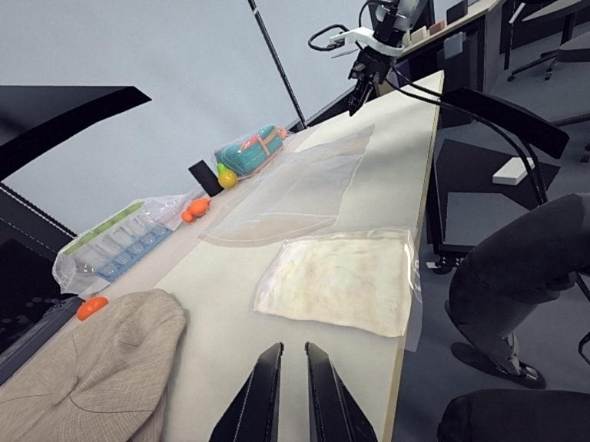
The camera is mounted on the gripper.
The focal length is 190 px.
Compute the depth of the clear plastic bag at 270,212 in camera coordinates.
25.8cm

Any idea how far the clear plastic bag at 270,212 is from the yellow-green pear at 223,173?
47.0cm

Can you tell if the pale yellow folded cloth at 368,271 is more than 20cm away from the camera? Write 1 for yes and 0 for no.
0

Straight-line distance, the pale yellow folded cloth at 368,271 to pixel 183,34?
133.6cm

